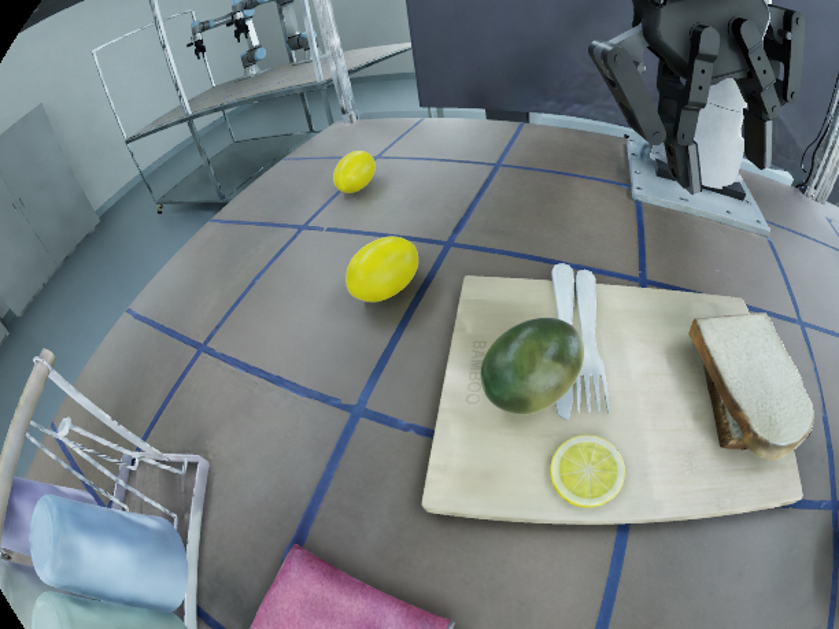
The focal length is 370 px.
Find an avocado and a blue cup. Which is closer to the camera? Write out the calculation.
Avocado: at (513, 366), depth: about 24.4 cm
Blue cup: at (119, 543), depth: about 12.5 cm
Depths: 12.5 < 24.4
Closer: blue cup
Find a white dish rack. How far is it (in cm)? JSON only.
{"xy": [88, 404], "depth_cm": 18.4}
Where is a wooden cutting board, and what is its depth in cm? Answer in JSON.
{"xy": [468, 457], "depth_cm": 26.5}
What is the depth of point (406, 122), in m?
0.782
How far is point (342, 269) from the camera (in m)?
0.439
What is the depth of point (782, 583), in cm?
17.2
